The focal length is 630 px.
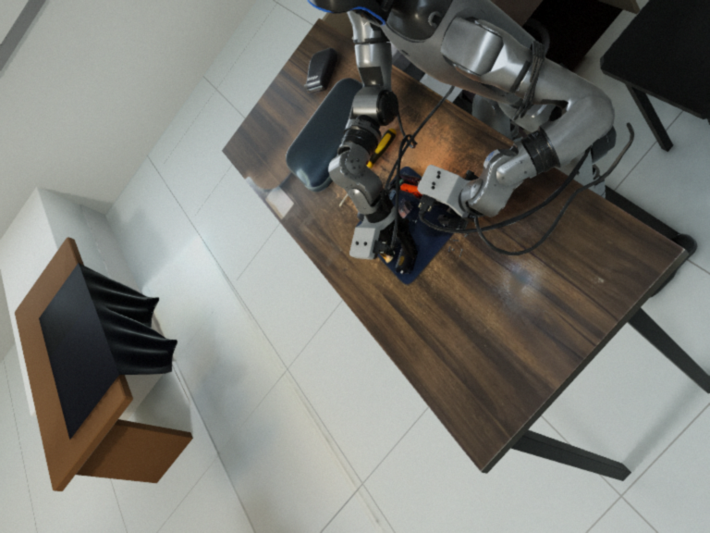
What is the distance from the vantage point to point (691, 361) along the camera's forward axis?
4.413 feet

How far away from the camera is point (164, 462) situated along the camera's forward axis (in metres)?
2.65

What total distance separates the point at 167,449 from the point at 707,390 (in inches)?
78.93

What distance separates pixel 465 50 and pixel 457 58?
17mm

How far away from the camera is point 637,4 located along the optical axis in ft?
6.54

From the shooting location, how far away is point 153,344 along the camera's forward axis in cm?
260.8

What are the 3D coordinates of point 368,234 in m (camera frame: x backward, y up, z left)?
(-1.151, 0.058, -0.024)

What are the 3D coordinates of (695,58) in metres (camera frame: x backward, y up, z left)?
(-1.355, 0.443, -0.727)

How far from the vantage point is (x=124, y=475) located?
8.438 feet

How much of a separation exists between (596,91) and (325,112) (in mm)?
738

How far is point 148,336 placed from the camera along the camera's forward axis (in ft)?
8.63

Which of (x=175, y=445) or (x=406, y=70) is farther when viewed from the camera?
(x=175, y=445)

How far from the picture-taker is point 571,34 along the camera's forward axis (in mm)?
2151

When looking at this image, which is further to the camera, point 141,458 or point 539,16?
point 141,458

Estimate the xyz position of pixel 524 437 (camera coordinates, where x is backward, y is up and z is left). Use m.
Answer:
(-1.129, -0.303, -0.302)

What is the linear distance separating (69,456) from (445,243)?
1818 millimetres

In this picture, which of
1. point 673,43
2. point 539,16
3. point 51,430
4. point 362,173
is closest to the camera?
point 362,173

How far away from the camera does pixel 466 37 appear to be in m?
0.93

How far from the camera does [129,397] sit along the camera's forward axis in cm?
227.0

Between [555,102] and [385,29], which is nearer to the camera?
[555,102]

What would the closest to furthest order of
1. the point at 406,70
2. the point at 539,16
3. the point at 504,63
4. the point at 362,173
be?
the point at 504,63, the point at 362,173, the point at 406,70, the point at 539,16

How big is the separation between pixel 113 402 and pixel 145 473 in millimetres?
506

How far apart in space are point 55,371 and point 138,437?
1.506 ft
